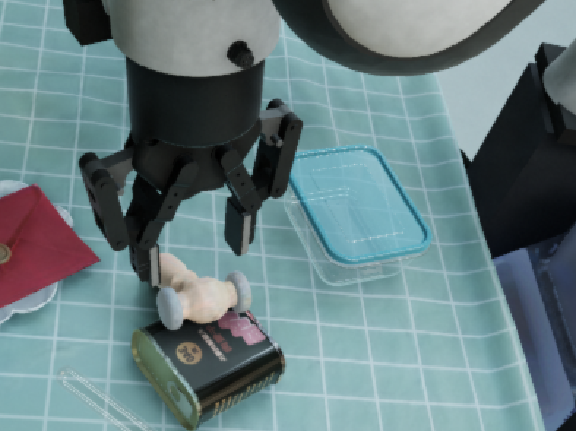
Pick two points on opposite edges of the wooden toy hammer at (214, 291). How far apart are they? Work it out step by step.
Physical span ≈ 7.6 cm
Edges: (159, 291), (251, 291)
Span in the image = 251 − 159 = 92 px
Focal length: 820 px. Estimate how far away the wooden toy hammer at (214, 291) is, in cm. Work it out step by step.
Depth = focal length × physical span / span in the image = 820 × 7.6 / 92 = 67.7 cm
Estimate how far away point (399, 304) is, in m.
0.808
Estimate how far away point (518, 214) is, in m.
1.138
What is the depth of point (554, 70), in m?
1.035
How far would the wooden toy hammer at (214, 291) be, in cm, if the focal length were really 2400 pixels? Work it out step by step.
Depth = focal length × physical span / span in the image = 2400 × 7.6 / 92 = 198.3 cm
